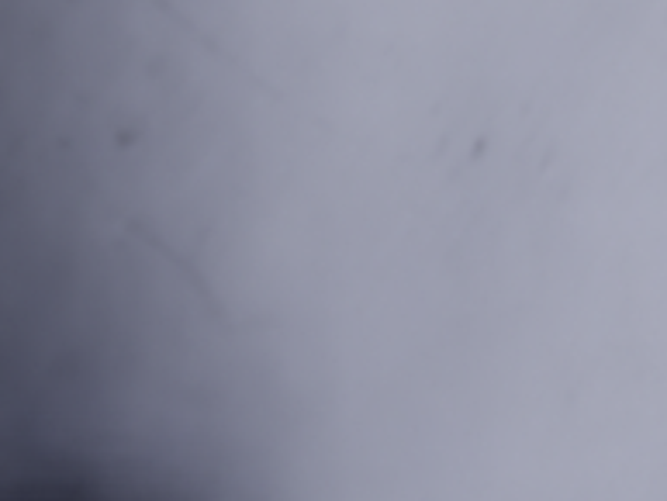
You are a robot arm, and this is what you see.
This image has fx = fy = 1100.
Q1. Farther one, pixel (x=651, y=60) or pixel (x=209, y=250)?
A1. pixel (x=651, y=60)

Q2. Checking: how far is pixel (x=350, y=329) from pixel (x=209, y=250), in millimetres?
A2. 19 mm

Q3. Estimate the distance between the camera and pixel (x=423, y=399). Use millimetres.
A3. 126 mm

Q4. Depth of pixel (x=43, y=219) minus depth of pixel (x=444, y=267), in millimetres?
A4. -21 mm

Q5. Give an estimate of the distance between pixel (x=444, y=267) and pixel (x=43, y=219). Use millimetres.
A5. 45 mm

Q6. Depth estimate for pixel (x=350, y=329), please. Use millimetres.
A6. 121 mm

